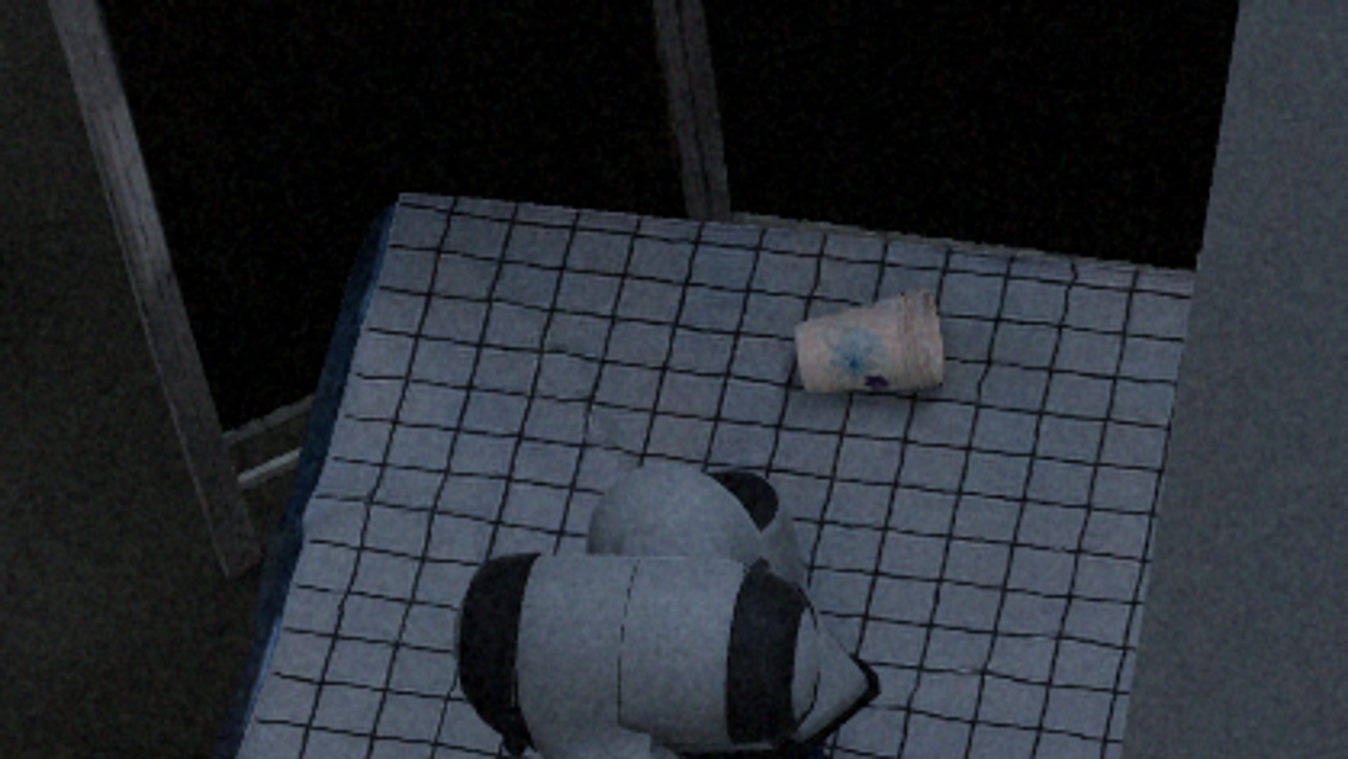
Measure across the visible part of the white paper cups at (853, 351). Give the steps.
Real size ≈ 8.0 cm
Edges: (798, 361), (903, 343)
Size in the image = √((903 - 798)² + (361 - 343)²) = 107 px
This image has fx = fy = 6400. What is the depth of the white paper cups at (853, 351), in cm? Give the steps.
Distance from the camera = focal length × real size / size in the image = 6400 × 8.0 / 107 = 478.5 cm
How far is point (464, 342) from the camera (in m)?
4.757
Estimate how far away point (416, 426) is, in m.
4.721
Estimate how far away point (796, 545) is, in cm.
424.5
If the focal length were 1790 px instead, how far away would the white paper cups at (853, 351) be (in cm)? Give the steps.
Distance from the camera = focal length × real size / size in the image = 1790 × 8.0 / 107 = 133.8 cm
